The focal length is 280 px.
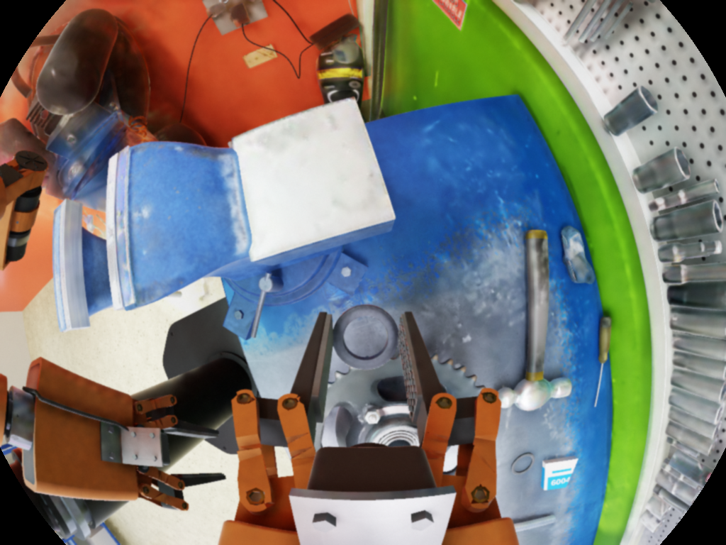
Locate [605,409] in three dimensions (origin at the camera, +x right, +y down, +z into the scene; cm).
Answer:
(38.6, 21.8, 28.4)

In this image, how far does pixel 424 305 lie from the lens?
0.308 meters

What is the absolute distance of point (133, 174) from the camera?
0.145 m

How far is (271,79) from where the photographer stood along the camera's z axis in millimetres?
823

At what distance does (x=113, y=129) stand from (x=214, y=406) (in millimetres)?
651

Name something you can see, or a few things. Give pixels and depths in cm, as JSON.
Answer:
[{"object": "socket", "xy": [629, 110], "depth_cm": 12.3}, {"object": "blue bench vise", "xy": [193, 207], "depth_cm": 16.0}, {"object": "hammer", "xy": [522, 395], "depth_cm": 27.2}]

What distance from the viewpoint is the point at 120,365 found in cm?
114.0

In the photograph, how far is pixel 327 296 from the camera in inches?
12.34

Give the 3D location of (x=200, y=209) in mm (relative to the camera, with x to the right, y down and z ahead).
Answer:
(-110, -42, 163)

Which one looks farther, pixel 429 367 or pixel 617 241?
pixel 617 241

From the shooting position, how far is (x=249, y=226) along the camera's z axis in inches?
7.15

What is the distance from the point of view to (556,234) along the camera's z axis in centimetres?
30.4

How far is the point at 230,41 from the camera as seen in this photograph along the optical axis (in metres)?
0.578

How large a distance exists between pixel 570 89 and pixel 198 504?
2.217m

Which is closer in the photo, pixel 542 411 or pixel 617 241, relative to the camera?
pixel 617 241

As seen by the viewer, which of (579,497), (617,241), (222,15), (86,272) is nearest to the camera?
(86,272)

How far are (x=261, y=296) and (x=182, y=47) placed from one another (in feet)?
2.837

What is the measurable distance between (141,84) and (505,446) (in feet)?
3.988
